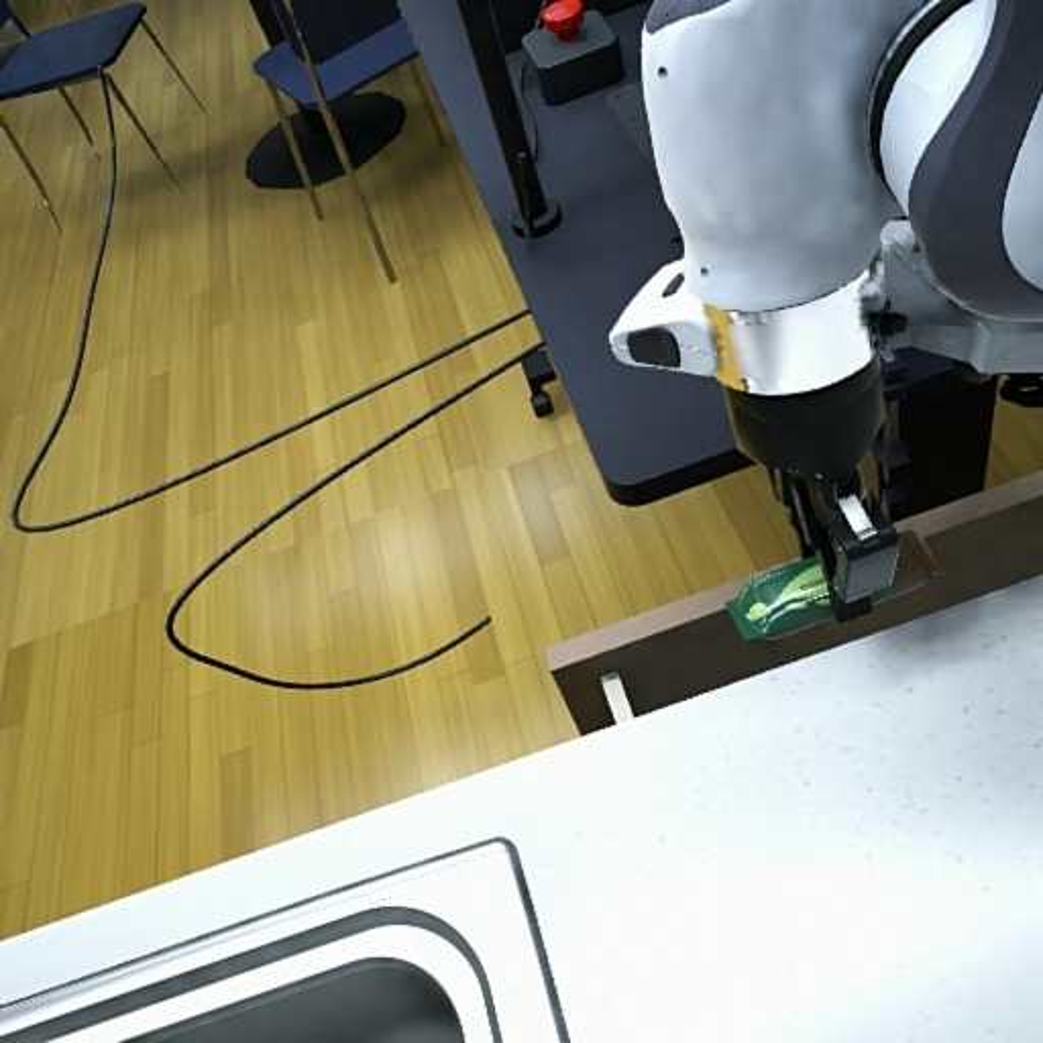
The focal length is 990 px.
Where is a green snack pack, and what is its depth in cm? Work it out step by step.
Pixel: (781, 608)
Opposite edges: (768, 572), (790, 633)
Apparent size = √((790 − 768)² + (633 − 572)²) = 65 px
Physical size ≈ 4.0 cm
Depth = focal length × physical size ÷ apparent size = 990 × 4.0 ÷ 65 = 60.9 cm
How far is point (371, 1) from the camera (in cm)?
210.4
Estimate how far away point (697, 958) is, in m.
0.478
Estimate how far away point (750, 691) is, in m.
0.560
